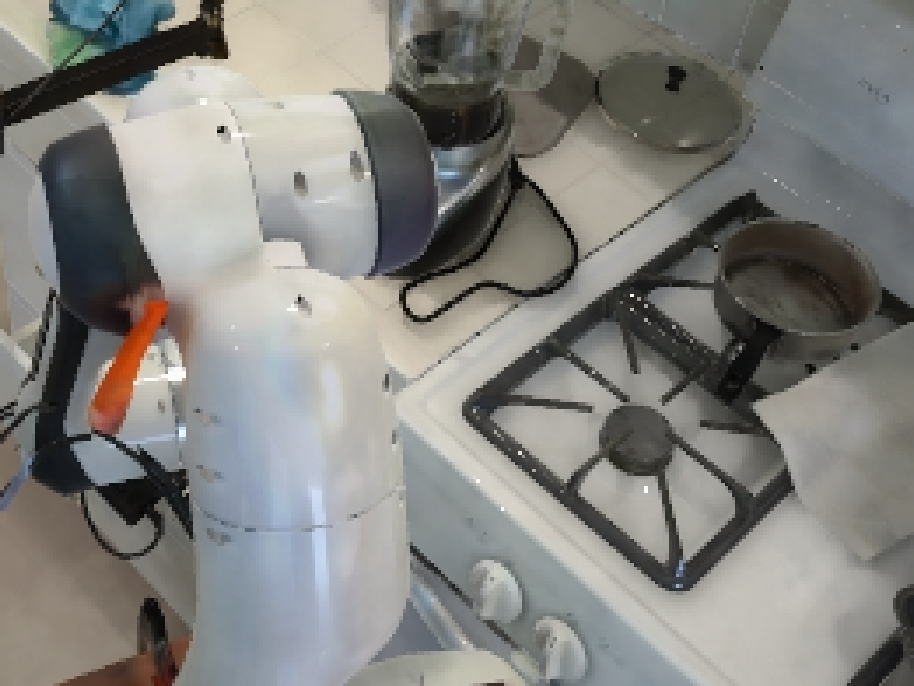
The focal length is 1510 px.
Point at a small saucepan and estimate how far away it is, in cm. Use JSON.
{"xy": [789, 288], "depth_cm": 153.6}
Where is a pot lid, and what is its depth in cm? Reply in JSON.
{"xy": [712, 113], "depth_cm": 170.3}
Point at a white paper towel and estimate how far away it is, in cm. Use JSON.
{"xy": [842, 442], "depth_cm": 141.8}
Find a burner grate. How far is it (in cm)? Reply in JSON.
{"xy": [593, 313], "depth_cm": 151.5}
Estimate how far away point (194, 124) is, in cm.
77.7
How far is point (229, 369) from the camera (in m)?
0.713
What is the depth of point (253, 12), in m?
1.799
